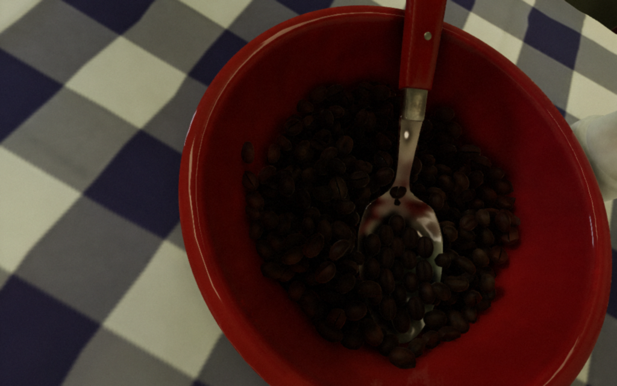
Prompt: Between pixel (x=290, y=356) and pixel (x=26, y=102), what's closest to the camera?
A: pixel (x=26, y=102) B: pixel (x=290, y=356)
Response: B

Prompt: What's the distance from my viewpoint to pixel (x=70, y=353)?
A: 6.6 cm B: 12.7 cm
Response: B

Prompt: Say the depth of pixel (x=409, y=60).
A: 7.0 cm B: 25.7 cm C: 49.4 cm D: 13.4 cm
Response: D

Prompt: Pixel (x=444, y=134) — depth?
A: 76.0 cm B: 16.7 cm C: 45.8 cm D: 27.6 cm
Response: B

Prompt: Checking: how far is pixel (x=613, y=148) from my camera right now?
A: 26.3 cm B: 3.4 cm C: 6.7 cm D: 13.2 cm
Response: D

